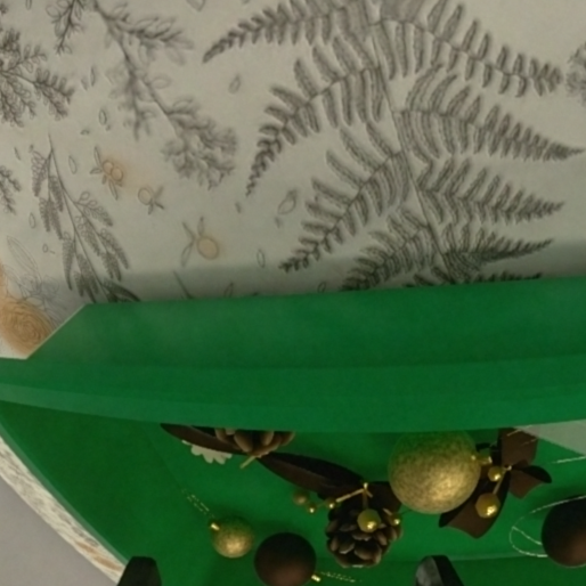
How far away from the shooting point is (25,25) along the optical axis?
0.375 feet

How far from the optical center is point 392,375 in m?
0.096

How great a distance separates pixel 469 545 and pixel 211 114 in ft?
0.916

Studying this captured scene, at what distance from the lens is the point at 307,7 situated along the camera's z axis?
10.3cm

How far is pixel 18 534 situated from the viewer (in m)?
0.368

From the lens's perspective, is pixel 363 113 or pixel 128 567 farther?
pixel 363 113

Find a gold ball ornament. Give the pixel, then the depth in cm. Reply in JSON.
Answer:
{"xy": [440, 472], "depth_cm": 15.1}

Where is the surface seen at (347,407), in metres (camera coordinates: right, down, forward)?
(0.012, 0.024, 0.094)

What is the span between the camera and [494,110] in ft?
0.360

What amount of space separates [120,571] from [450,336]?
52.3 centimetres

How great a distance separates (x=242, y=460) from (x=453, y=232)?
0.512 ft

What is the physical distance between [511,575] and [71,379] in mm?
286

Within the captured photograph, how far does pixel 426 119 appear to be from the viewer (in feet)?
0.379

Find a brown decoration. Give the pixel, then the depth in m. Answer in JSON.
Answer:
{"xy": [367, 521], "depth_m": 0.182}

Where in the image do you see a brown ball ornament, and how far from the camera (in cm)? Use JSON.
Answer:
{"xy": [585, 526], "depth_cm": 17.2}

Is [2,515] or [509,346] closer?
[509,346]

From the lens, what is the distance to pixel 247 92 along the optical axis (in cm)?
12.0

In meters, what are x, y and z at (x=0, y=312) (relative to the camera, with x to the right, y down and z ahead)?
(-0.150, 0.012, 0.201)

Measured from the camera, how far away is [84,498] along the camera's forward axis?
0.177 m

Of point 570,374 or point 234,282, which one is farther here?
point 234,282
